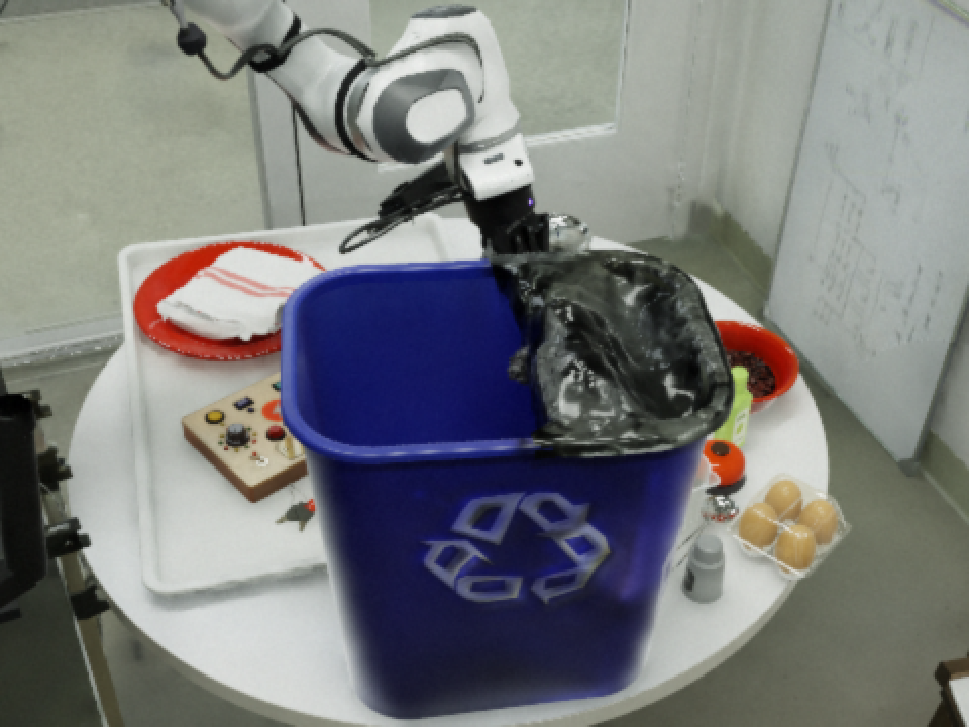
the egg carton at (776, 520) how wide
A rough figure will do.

0.1 metres

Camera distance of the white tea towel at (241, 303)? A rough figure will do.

1.7 metres

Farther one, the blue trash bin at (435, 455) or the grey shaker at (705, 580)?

the grey shaker

